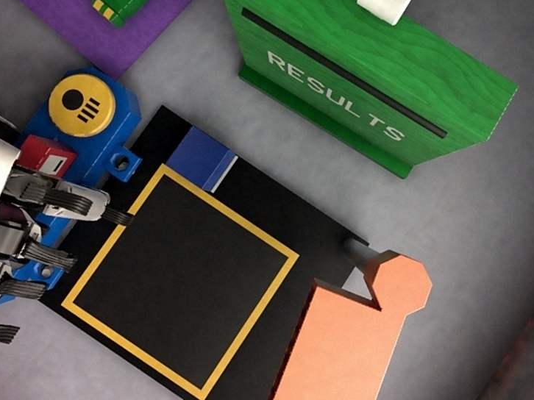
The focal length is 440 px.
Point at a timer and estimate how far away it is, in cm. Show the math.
Pixel: (109, 116)
Opposite edges: (45, 100), (139, 163)
Apparent size = √((139 − 45)² + (163 − 100)²) = 113 px
Real size ≈ 6.8 cm
Distance from the camera = focal length × real size / apparent size = 440 × 6.8 / 113 = 26.5 cm
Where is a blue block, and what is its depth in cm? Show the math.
Pixel: (193, 162)
Opposite edges: (186, 179), (214, 139)
Apparent size = √((214 − 186)² + (179 − 139)²) = 49 px
Real size ≈ 3.0 cm
Distance from the camera = focal length × real size / apparent size = 440 × 3.0 / 49 = 26.9 cm
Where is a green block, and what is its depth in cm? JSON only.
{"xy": [118, 3], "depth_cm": 29.1}
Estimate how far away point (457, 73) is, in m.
0.186
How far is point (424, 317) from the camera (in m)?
0.303
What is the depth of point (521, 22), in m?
0.327
